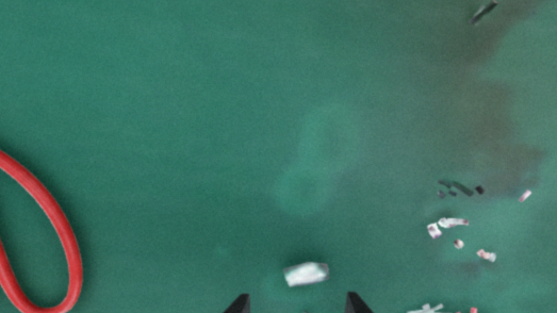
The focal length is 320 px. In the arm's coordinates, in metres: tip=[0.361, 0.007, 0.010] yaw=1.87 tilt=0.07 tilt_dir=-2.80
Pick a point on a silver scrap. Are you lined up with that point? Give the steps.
Silver scrap: at (305, 269)
Spot straight below the gripper: (299, 270)
Gap right in the picture ≈ 0.002 m
Gap up in the picture ≈ 0.000 m
Picture right, in the arm's axes = (cos(yaw), sin(yaw)) = (cos(1.87), sin(1.87)) = (-0.295, 0.956)
Picture up, in the arm's axes = (-sin(yaw), cos(yaw)) = (-0.956, -0.295)
Move = gap right * picture right + gap up * picture up = 0.002 * (-0.295, 0.956) + 0.000 * (-0.956, -0.295) = (-0.001, 0.002) m
New position = tip + move = (0.361, 0.007) + (-0.001, 0.002) = (0.360, 0.009) m
Distance to move = sqrt((-0.001)^2 + 0.002^2) = 0.002 m
Lined up (within 0.02 m)? 0.002 < 0.02, so yes
